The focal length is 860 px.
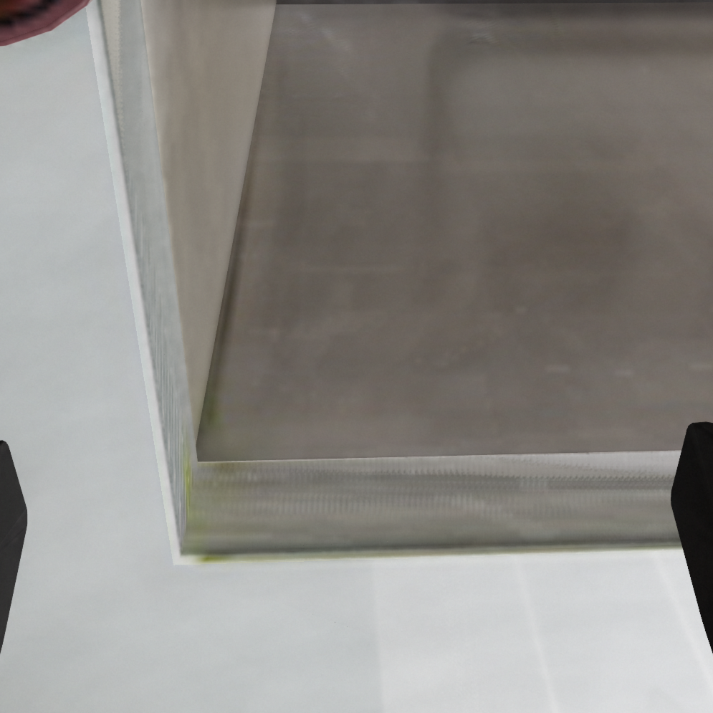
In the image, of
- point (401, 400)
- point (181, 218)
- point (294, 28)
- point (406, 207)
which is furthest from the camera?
point (294, 28)

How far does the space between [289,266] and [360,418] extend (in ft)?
0.359

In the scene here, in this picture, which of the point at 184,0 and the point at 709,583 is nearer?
the point at 709,583

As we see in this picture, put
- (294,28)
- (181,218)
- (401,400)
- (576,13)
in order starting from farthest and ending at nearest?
1. (576,13)
2. (294,28)
3. (401,400)
4. (181,218)

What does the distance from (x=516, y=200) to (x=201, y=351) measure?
209mm

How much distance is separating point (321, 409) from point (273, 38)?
1.639 feet

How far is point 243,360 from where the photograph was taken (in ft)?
1.012

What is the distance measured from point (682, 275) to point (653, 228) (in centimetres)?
4.6

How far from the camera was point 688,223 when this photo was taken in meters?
0.406

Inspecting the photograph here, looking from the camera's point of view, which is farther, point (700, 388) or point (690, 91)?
point (690, 91)

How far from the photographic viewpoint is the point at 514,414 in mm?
282

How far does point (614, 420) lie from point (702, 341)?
2.58 inches

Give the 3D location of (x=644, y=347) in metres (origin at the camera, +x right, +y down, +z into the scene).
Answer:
(0.106, -0.003, 0.316)

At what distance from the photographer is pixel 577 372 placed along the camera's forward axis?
0.992 feet

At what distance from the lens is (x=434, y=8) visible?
2.595 feet

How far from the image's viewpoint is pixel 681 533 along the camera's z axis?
0.117 meters

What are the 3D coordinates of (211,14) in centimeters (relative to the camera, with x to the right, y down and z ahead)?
(-5.7, -13.4, 33.8)

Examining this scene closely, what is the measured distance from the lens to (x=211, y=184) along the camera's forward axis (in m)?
0.322

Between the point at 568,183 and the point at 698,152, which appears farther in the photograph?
the point at 698,152

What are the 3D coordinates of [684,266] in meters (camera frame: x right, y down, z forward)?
(0.141, -0.039, 0.370)

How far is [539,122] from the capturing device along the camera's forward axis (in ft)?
1.728

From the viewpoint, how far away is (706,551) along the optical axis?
109 millimetres

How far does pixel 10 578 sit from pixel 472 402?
195 mm
